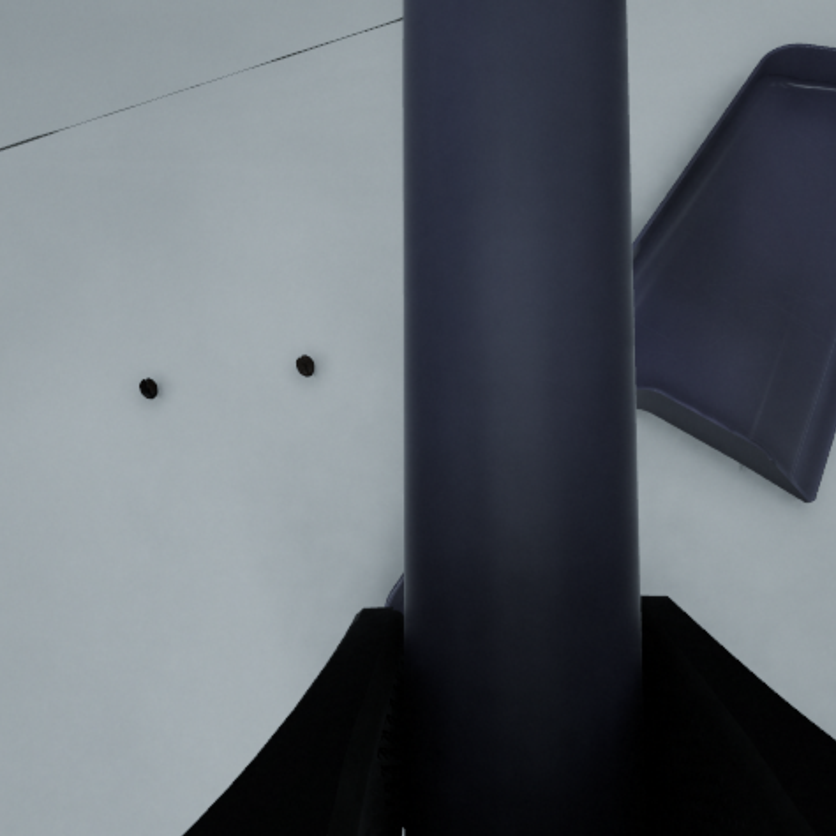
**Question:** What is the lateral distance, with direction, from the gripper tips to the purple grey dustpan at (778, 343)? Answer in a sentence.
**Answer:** Centering the tool tip on the purple grey dustpan calls for a sideways translation of 5.3 inches to the right.

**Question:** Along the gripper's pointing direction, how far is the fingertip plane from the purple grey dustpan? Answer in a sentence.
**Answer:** Projected onto the approach axis, the distance from the fingertips to the purple grey dustpan comes to 8.5 inches.

